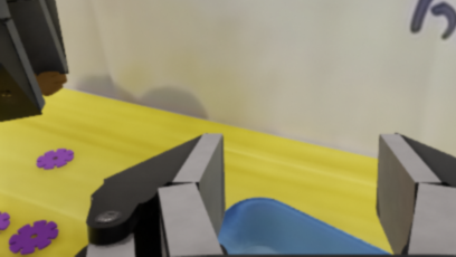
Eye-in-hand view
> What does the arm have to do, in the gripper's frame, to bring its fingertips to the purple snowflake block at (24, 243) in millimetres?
197 left, 118 down, 150 forward
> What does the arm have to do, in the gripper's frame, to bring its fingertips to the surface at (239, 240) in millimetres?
38 left, 113 down, 145 forward
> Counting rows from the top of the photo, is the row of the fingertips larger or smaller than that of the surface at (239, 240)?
smaller
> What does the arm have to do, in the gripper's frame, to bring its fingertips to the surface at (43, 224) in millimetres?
193 left, 113 down, 168 forward
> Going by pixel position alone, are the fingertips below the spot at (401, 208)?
no
